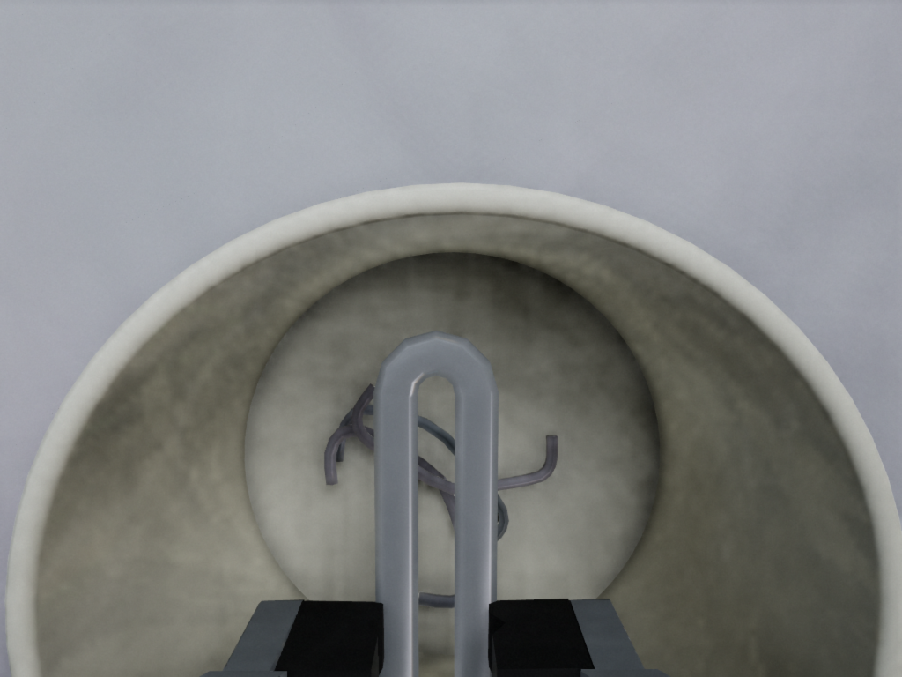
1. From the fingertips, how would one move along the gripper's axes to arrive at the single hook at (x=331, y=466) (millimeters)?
20 millimeters left / 10 millimeters up / 45 millimeters forward.
